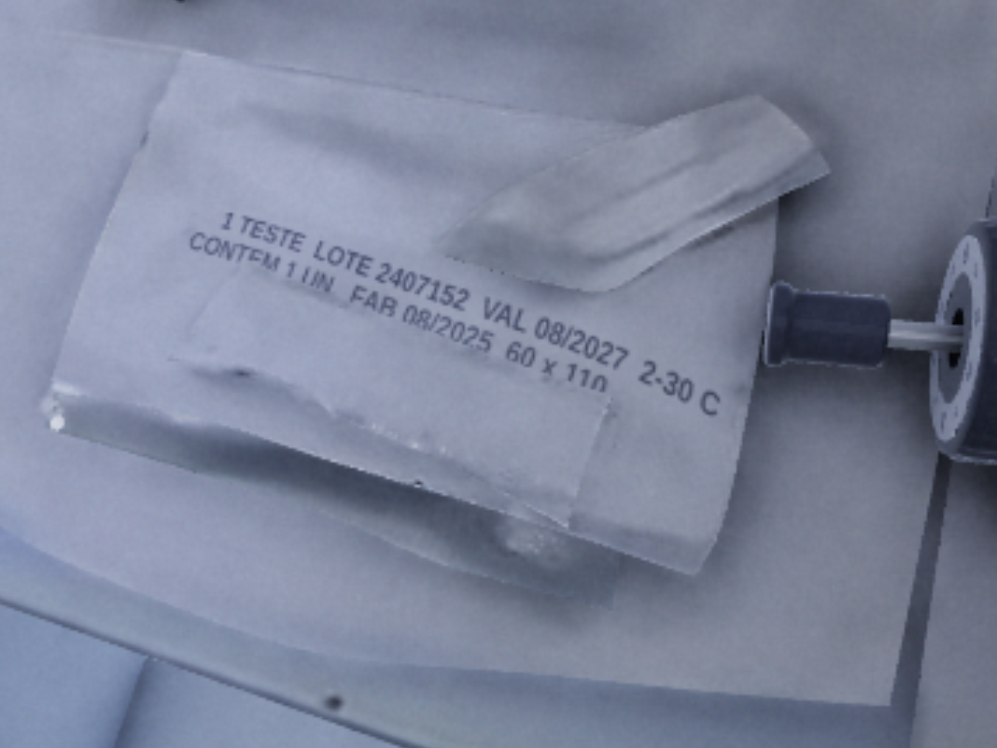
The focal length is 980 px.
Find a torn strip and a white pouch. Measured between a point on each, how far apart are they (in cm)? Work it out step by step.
Torn strip: pixel (592, 236), depth: about 13.9 cm
White pouch: pixel (194, 214), depth: about 15.8 cm
Difference across the image: about 6.2 cm
Depth difference = 15.8 - 13.9 = 1.9 cm
Total distance = sqrt(difference across the image^2 + depth difference^2) = sqrt(6.2^2 + 1.9^2) = 6.5 cm
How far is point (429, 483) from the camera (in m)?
0.135
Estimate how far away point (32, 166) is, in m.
0.175
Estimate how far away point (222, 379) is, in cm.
14.7
